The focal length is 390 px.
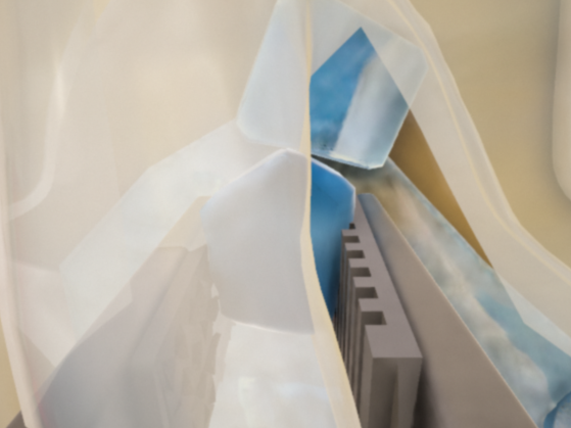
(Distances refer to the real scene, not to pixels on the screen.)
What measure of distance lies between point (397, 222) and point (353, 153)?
0.082ft

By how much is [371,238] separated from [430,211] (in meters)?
0.06

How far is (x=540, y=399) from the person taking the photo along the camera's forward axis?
0.349ft

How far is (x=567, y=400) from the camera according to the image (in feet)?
0.34

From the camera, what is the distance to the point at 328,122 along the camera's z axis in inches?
3.50

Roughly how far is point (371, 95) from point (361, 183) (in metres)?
0.02

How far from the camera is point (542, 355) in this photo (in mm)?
106

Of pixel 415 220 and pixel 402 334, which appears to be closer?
pixel 402 334

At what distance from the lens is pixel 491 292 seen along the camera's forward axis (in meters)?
0.11

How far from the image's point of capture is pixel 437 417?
0.092 feet

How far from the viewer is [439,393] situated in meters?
0.03

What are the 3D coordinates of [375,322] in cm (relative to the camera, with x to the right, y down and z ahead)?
(0.9, 1.0, 3.8)

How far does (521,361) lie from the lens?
105 millimetres

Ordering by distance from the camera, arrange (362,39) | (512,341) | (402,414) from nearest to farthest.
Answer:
(402,414), (362,39), (512,341)

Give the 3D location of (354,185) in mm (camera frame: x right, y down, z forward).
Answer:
(19, -8, 103)

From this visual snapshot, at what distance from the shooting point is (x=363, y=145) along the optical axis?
8.9cm

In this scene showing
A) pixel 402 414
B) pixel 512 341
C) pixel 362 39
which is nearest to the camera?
pixel 402 414

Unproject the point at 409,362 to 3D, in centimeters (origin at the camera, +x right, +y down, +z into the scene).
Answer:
(1.0, 1.2, 3.2)

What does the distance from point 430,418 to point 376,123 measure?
69mm

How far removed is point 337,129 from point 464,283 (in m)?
0.05

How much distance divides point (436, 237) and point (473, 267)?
1.3 cm

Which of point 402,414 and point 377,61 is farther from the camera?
point 377,61

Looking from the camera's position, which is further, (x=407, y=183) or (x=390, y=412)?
(x=407, y=183)
